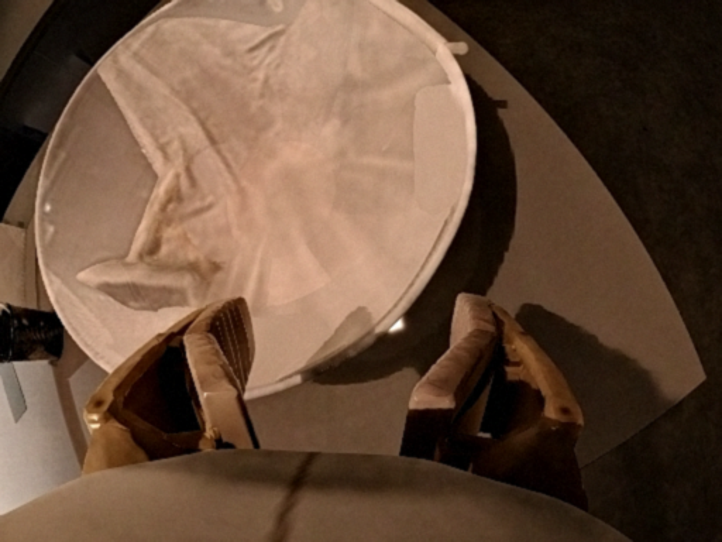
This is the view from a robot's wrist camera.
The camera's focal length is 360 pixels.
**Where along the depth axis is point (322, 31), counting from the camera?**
Its depth is about 244 millimetres.

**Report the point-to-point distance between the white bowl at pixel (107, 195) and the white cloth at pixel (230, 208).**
111 millimetres or so.

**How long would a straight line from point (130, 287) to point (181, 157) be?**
Close to 122 millimetres.

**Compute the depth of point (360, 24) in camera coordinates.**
Around 226 millimetres.

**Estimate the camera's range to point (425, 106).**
217 millimetres.

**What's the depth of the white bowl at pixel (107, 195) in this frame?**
I'd say 247 millimetres.

